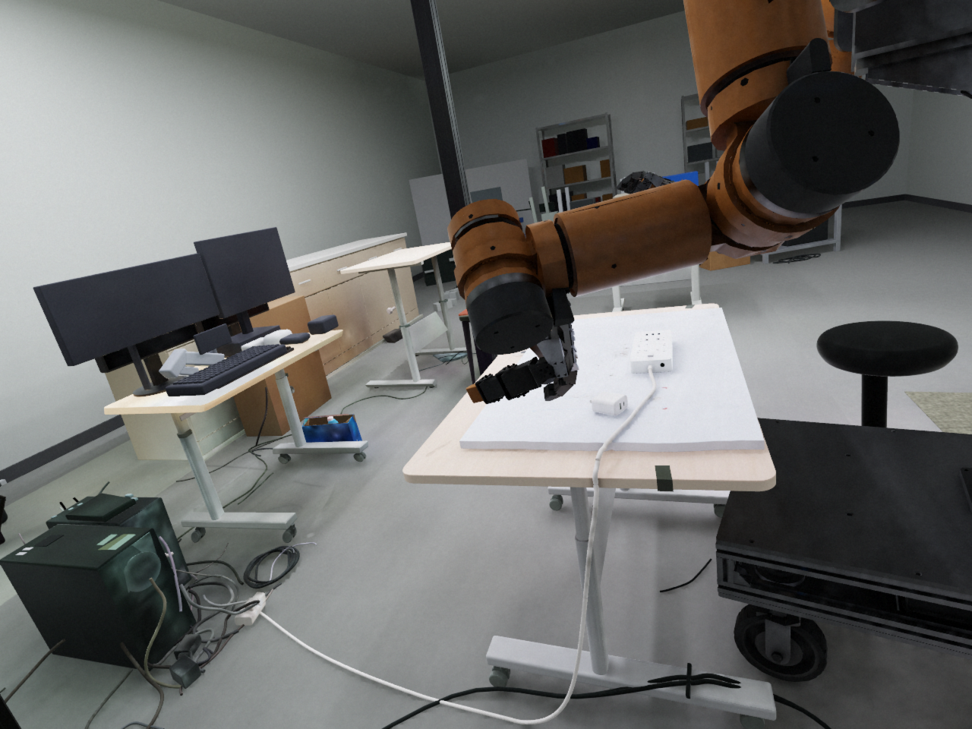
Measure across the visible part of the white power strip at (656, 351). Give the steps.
Actual size ≈ 8.6 cm
Edge pixels: (631, 351), (672, 351)
Apparent size = 672 − 631 = 41 px
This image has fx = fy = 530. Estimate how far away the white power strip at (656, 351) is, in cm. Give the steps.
Distance from the camera = focal length × actual size ÷ apparent size = 530 × 8.6 ÷ 41 = 111.2 cm
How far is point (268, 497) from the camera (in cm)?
229.1
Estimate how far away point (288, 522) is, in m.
1.925
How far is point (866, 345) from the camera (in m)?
1.389
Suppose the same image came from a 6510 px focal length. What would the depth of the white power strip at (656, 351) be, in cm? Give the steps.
Distance from the camera = focal length × actual size ÷ apparent size = 6510 × 8.6 ÷ 41 = 1365.5 cm
